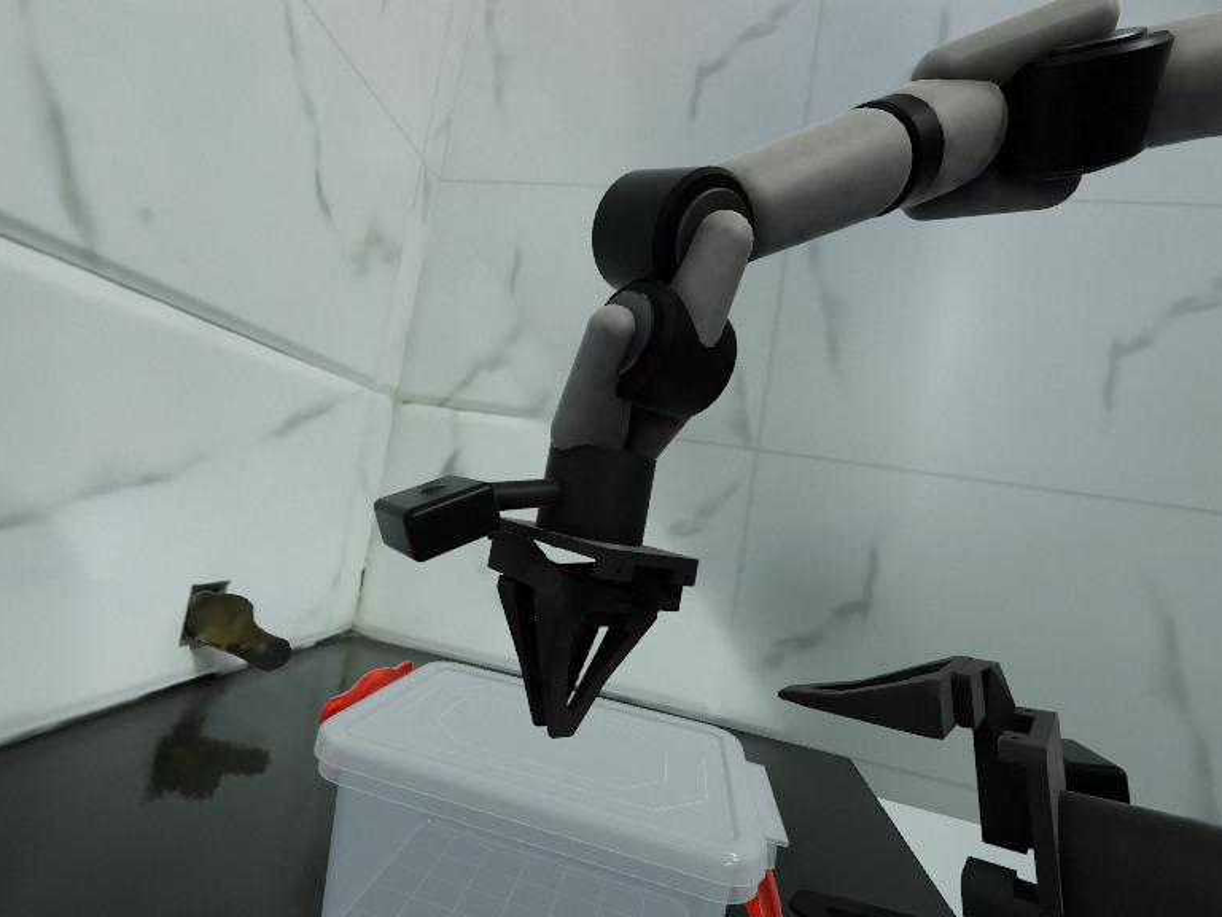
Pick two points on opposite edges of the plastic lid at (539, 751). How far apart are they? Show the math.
Actual span: about 20.6 cm
Edge pixels: (364, 698), (782, 825)
Apparent span = sqrt((782 - 364)^2 + (825 - 698)^2) = 437 px
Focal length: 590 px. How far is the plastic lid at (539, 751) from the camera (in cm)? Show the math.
Depth = focal length * actual span / apparent span = 590 * 20.6 / 437 = 27.8 cm
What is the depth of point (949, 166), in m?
0.339
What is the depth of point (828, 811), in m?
0.480
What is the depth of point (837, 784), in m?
0.538
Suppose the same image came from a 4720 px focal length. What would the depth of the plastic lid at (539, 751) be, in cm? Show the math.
Depth = focal length * actual span / apparent span = 4720 * 20.6 / 437 = 222.5 cm
